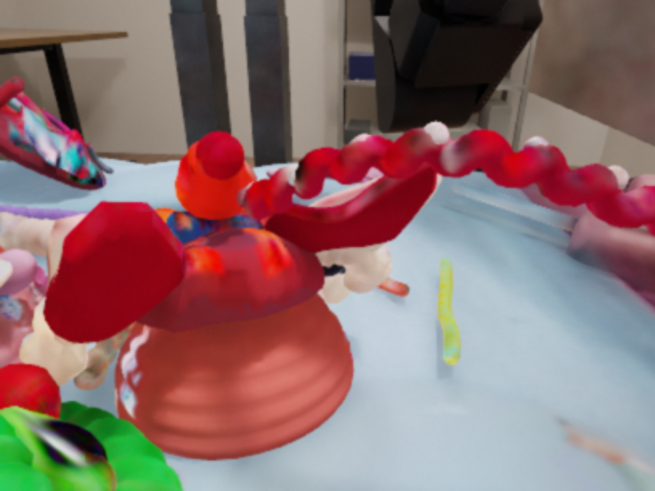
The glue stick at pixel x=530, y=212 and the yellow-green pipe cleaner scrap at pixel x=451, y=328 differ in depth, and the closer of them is the yellow-green pipe cleaner scrap.
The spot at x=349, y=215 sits 10.1 centimeters from the camera.
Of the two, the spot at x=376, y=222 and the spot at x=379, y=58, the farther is the spot at x=379, y=58.
